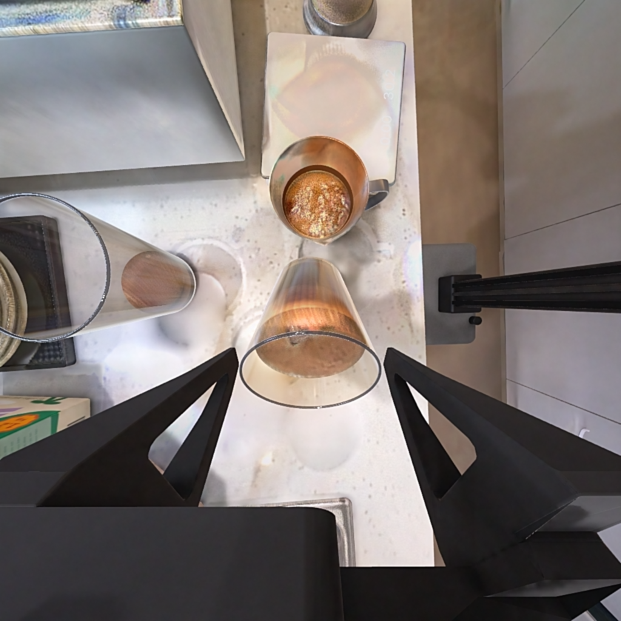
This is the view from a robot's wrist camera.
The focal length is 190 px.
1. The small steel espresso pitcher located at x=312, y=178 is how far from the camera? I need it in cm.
16.0 centimeters
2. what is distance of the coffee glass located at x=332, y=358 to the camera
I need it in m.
0.128 meters
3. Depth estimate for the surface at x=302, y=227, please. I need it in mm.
162 millimeters
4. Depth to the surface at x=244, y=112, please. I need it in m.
0.186 meters
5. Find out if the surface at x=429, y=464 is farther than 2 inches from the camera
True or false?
true
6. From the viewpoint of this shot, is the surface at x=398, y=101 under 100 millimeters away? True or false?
false
